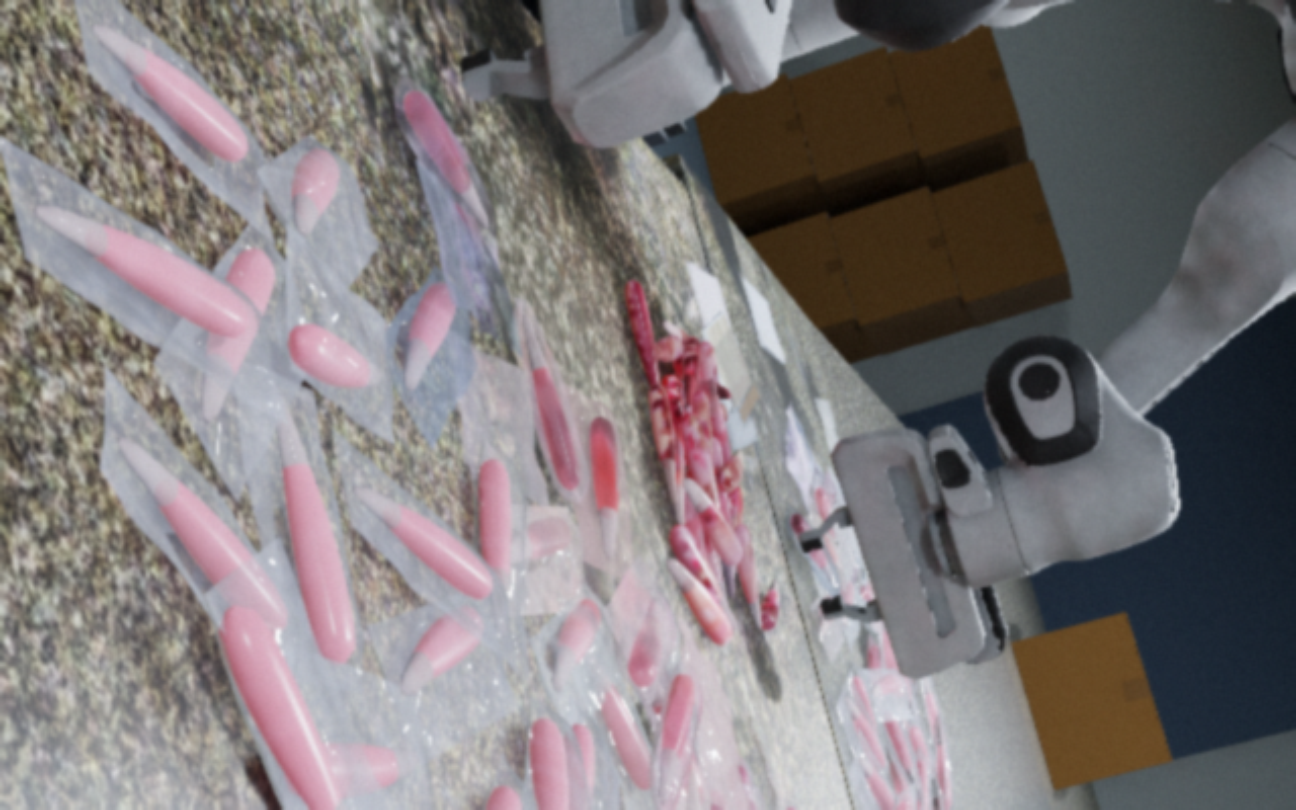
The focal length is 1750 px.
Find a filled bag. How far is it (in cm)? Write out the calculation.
Location: (574, 476)
Opposite edges: (519, 298), (577, 506)
Size in pixels = √((577 - 519)² + (506 - 298)²) = 216 px
True size ≈ 11.6 cm
Depth = focal length · true size / size in pixels = 1750 · 11.6 / 216 = 94.0 cm
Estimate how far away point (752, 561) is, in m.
1.34
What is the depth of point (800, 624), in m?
1.58
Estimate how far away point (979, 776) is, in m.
2.62
